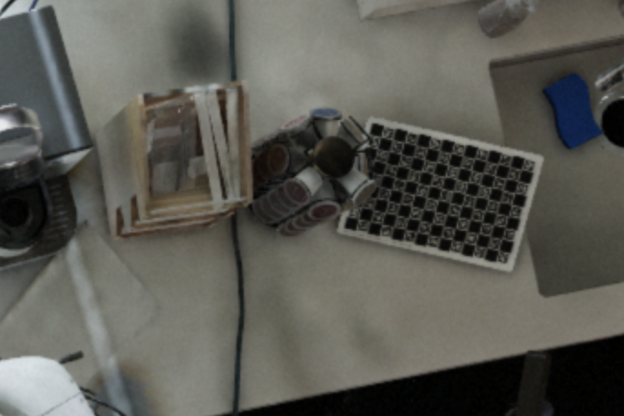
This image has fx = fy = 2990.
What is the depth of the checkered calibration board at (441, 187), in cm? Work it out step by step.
Real size ≈ 19.9 cm
Edge pixels: (426, 252), (454, 134)
Apparent size = √((454 − 426)² + (252 − 134)²) = 121 px
Distance from the camera = focal length × real size / apparent size = 2990 × 19.9 / 121 = 491.7 cm
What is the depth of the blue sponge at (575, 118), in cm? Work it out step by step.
Real size ≈ 11.6 cm
Edge pixels: (562, 79), (584, 143)
Apparent size = √((584 − 562)² + (143 − 79)²) = 68 px
Distance from the camera = focal length × real size / apparent size = 2990 × 11.6 / 68 = 510.1 cm
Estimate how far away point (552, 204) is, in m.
5.132
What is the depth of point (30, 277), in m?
4.849
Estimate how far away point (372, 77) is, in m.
4.940
